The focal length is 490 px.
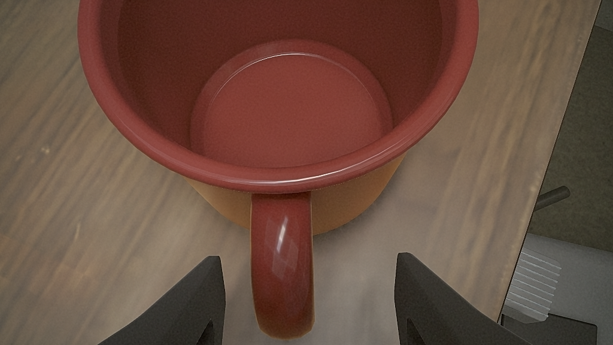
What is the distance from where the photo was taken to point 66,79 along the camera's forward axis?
198 millimetres

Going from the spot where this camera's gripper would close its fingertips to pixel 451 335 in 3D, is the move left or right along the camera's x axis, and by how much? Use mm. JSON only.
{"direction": "right", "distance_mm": 21}

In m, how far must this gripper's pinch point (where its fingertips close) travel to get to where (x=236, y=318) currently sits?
0.06

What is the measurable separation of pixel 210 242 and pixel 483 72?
126 millimetres

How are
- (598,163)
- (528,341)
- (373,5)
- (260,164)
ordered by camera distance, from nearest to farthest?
(373,5), (260,164), (528,341), (598,163)

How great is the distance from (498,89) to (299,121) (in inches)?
3.17

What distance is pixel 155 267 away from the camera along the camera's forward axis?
6.77 inches

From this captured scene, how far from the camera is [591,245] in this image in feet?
3.42

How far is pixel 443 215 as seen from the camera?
0.18 meters

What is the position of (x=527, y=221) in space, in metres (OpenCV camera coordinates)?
(0.079, 0.018, 0.175)

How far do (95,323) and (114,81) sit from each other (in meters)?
0.10

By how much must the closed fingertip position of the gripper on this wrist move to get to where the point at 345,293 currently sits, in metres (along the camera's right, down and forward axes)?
(0.013, 0.017, 0.051)

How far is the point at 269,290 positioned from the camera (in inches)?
4.01

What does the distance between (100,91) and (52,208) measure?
0.310 ft

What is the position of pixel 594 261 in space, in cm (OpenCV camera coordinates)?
(48.7, 15.0, 82.8)

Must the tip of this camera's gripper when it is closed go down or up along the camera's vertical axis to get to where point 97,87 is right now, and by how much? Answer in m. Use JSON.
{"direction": "up", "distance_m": 0.043}

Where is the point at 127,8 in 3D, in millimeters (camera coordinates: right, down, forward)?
(-46, -42, 126)

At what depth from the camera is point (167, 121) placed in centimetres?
15.0

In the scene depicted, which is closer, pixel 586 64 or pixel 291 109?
pixel 291 109

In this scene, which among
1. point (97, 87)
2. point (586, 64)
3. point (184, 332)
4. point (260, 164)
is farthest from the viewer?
point (586, 64)

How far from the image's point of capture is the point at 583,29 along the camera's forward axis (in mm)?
202

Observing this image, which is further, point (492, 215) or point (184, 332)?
point (492, 215)

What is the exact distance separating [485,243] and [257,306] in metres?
0.10

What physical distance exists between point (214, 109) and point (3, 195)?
0.08m

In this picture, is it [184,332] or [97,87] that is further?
[97,87]

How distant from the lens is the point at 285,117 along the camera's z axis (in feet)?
0.60

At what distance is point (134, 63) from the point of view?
129mm
